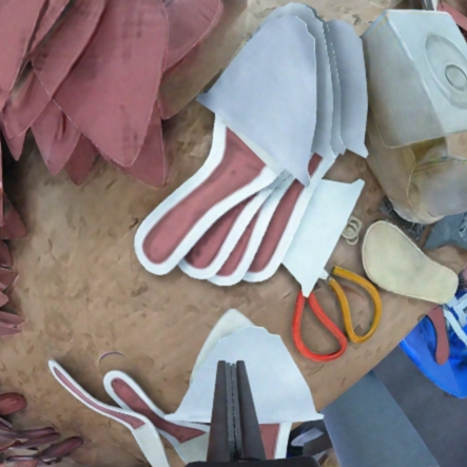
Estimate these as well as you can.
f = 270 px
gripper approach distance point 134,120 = 2 inches
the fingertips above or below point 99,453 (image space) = above
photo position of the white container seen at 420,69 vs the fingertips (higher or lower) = higher
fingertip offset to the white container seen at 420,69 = right 5 inches; up 8 inches; forward 2 inches
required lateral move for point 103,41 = left
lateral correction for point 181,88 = left
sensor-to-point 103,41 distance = 4 inches
